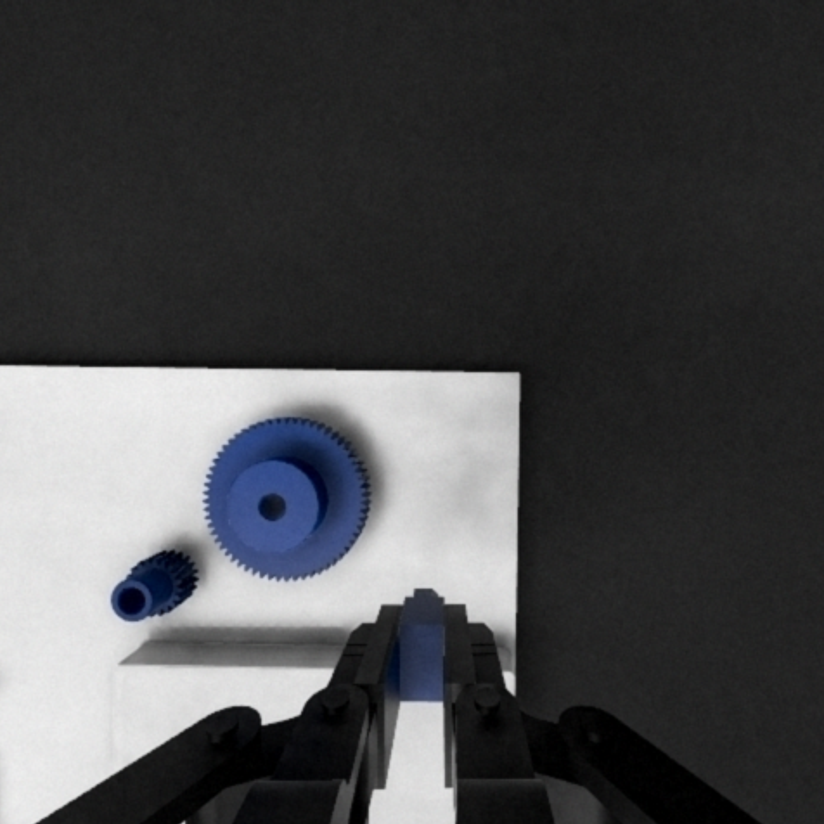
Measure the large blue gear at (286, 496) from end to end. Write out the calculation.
Physical span ≈ 6.2 cm
Edge pixels: (270, 579), (302, 418)
Span in pixels = √((302 - 270)² + (579 - 418)²) = 164 px
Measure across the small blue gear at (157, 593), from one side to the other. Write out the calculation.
Physical span ≈ 2.2 cm
Edge pixels: (141, 561), (167, 612)
Span in pixels = √((167 - 141)² + (612 - 561)²) = 57 px
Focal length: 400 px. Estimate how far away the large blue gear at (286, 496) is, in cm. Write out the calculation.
Depth = focal length · physical span / span in pixels = 400 · 6.2 / 164 = 15.1 cm
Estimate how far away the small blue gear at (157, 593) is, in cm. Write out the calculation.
Depth = focal length · physical span / span in pixels = 400 · 2.2 / 57 = 15.4 cm
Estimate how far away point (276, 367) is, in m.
0.166
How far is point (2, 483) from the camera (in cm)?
16.1
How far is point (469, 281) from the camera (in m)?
0.165
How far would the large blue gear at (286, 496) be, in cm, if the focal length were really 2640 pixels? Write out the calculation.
Depth = focal length · physical span / span in pixels = 2640 · 6.2 / 164 = 99.8 cm
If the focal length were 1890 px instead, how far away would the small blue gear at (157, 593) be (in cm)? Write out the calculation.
Depth = focal length · physical span / span in pixels = 1890 · 2.2 / 57 = 72.9 cm
